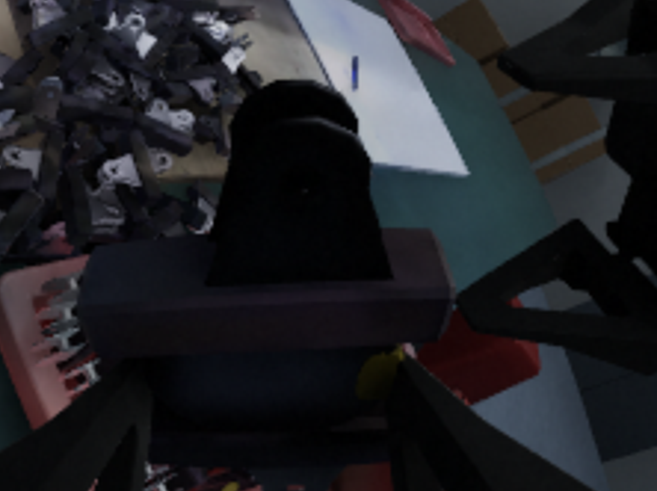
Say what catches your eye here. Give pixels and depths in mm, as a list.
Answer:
- white sheet [406,131]: 1112 mm

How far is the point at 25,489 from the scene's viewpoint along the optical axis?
5.6 centimetres

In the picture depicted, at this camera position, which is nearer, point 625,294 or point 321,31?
point 625,294

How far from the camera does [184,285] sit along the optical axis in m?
0.09

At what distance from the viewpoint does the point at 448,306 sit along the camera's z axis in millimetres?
89

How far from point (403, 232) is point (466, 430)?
35 millimetres

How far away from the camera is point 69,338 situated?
31.6cm

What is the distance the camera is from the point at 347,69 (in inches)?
39.15

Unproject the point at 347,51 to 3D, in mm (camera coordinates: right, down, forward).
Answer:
(42, -368, 1042)

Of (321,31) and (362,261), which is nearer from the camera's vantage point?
(362,261)

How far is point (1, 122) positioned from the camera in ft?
1.09

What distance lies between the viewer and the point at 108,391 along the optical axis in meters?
0.09

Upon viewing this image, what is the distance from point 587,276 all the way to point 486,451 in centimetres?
14.7

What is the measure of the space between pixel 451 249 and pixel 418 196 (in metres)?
0.12

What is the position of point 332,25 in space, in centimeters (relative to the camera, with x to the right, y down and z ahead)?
(1.6, -42.6, 104.8)

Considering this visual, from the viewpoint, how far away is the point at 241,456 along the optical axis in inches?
4.70

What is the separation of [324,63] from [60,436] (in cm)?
90.6

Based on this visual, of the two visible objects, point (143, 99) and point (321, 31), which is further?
point (321, 31)
